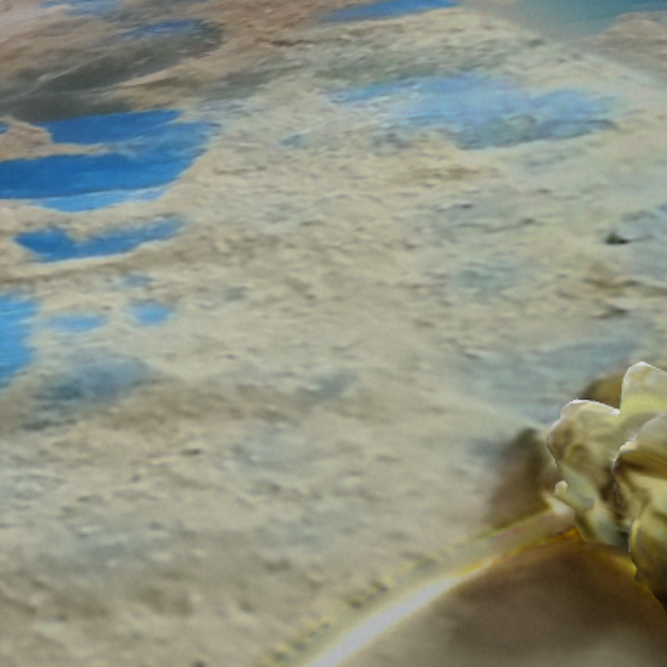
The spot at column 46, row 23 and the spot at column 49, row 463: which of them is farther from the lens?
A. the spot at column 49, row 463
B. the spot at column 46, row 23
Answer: B
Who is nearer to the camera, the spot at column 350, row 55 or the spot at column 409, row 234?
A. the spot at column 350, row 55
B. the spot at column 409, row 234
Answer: B
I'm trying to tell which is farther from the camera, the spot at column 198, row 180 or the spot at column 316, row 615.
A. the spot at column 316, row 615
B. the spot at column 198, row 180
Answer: B
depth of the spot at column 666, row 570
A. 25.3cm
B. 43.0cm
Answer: B
